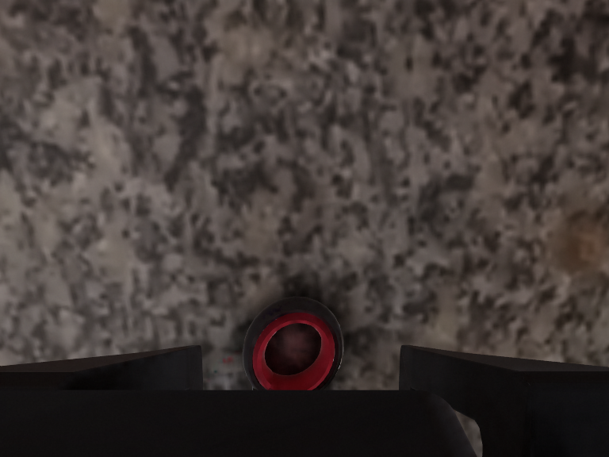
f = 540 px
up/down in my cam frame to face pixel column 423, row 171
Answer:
up
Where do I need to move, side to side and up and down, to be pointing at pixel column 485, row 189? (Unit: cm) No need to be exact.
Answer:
6 right, 5 up
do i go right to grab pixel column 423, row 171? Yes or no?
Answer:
yes
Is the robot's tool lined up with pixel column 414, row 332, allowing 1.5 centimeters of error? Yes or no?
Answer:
no
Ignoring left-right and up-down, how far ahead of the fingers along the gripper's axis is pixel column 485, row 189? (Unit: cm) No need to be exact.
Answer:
3
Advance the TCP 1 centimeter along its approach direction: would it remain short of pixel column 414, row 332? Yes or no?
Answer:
yes
